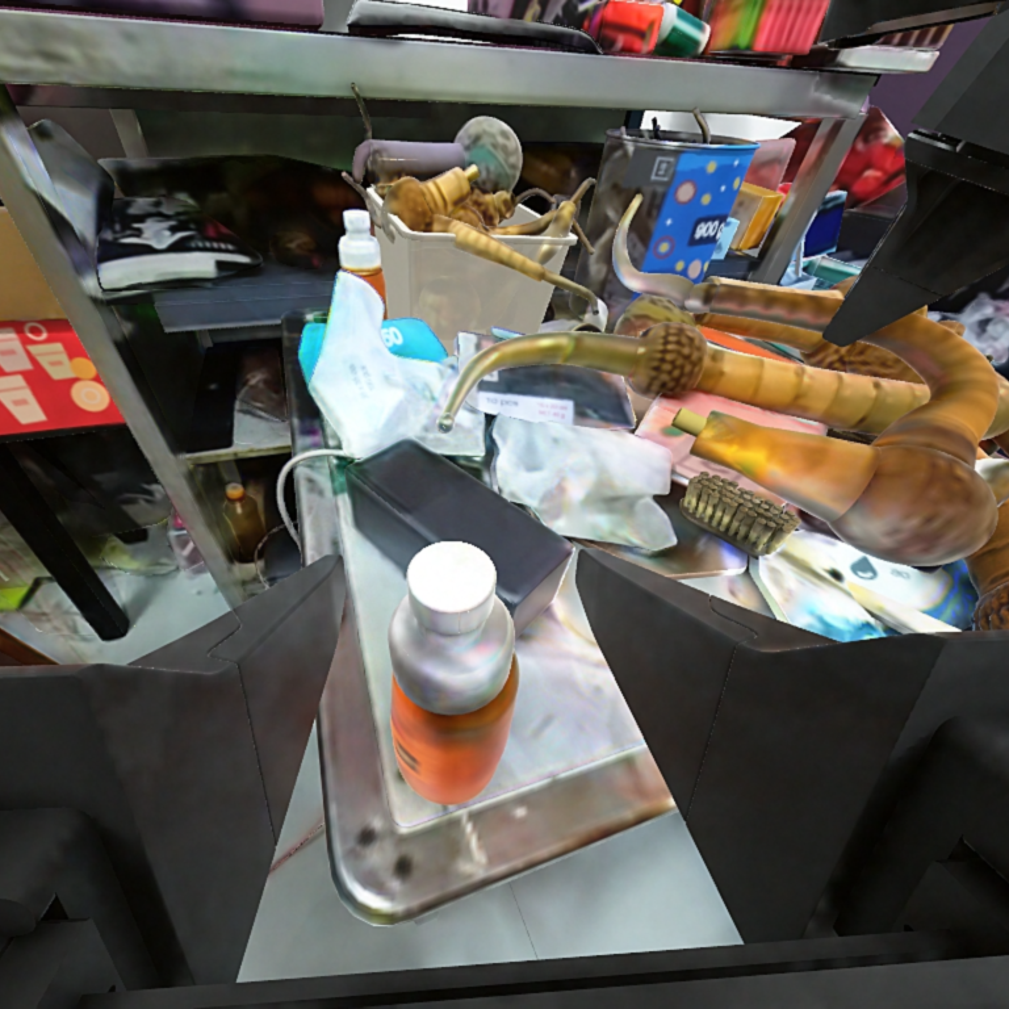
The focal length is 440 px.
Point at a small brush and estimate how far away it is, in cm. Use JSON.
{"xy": [717, 509], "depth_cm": 28.2}
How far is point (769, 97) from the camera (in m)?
0.52
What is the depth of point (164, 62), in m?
0.37
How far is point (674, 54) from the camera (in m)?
0.54
